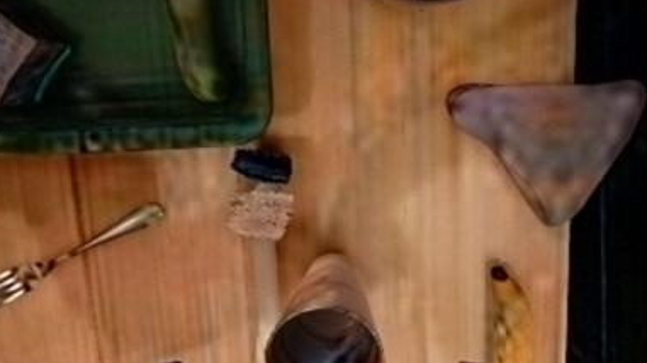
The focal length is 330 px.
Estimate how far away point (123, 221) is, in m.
0.302
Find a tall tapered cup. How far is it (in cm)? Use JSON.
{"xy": [342, 333], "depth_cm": 26.7}
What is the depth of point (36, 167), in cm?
30.3
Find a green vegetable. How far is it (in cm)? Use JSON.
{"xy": [204, 55], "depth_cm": 25.4}
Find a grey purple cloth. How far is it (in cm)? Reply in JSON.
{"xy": [585, 136], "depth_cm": 27.9}
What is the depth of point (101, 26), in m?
0.283
